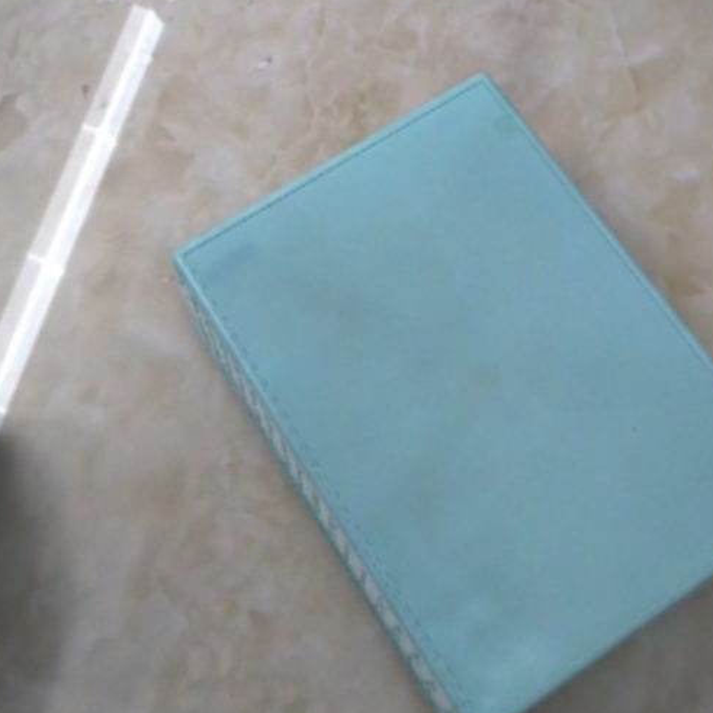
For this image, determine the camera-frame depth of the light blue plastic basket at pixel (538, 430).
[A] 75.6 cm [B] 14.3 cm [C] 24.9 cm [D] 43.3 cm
[D]
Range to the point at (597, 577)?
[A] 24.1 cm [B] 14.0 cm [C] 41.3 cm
[C]
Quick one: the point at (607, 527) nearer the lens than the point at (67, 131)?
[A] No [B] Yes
[B]
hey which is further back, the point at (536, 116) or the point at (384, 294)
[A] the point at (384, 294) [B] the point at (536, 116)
[B]
